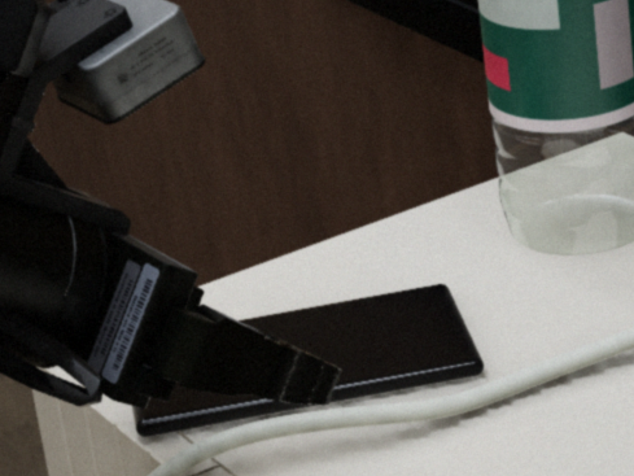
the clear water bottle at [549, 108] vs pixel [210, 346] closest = pixel [210, 346]
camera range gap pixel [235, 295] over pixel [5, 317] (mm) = 259
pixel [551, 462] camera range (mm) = 979
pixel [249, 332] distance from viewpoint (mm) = 896
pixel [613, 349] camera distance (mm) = 1035
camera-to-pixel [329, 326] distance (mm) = 1084
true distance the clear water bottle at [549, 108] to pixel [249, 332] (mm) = 246
